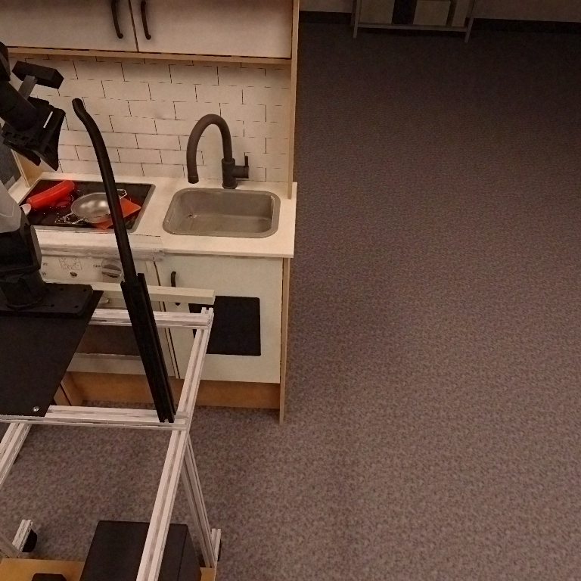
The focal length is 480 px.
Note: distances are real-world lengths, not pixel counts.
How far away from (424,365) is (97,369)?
99.9cm

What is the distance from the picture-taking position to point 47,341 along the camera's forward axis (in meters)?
0.76

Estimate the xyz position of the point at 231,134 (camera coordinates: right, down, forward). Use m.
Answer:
(-0.134, -0.352, 1.075)

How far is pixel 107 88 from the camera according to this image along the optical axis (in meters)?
1.02

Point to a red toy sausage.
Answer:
(62, 187)

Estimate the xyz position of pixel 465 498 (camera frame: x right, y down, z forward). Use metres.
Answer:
(0.458, 0.543, 1.247)

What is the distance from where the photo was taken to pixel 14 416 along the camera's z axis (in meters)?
0.66

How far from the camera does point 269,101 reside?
1.02 meters

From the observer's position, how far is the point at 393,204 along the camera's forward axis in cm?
227.8

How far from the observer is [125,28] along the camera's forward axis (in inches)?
35.14

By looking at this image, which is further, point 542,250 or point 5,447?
point 542,250

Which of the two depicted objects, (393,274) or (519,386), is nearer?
(519,386)

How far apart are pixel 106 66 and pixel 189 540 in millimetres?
945

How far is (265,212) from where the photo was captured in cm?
113.2

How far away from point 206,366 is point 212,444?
0.876 ft

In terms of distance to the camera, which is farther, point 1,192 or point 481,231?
point 481,231

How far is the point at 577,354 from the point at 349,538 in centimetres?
102.6

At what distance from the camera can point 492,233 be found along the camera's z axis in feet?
6.98

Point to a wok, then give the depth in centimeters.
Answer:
(91,212), 101.6 centimeters
